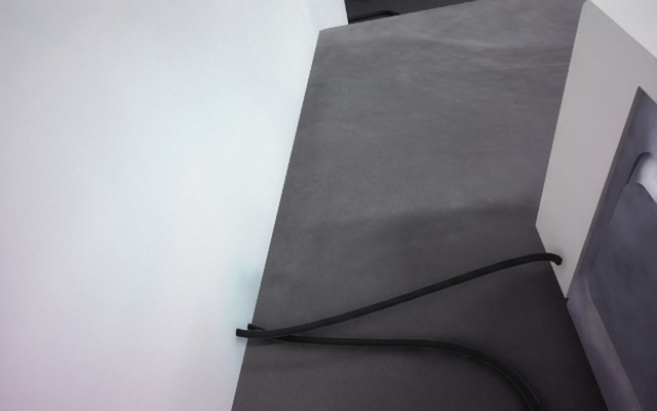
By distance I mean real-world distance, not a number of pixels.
* **the spot at 306,213 ↔ the spot at 13,101 distance:** 12 in
* **the spot at 543,101 depth value:** 20 in
* **the spot at 123,382 depth value:** 8 in
* **straight-line distance the spot at 543,101 to the spot at 505,332:** 13 in
* **depth of the spot at 306,213:** 17 in
* **Euclidean distance the spot at 351,254 to the spot at 236,167:** 5 in
